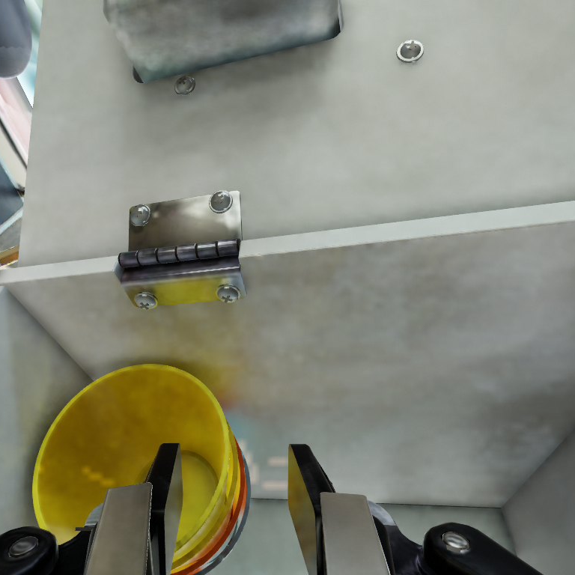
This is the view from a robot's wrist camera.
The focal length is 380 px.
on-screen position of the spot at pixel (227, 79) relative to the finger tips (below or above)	above
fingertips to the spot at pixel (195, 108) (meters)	0.138
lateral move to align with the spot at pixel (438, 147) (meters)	right by 0.068
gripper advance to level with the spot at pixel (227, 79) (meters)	0.035
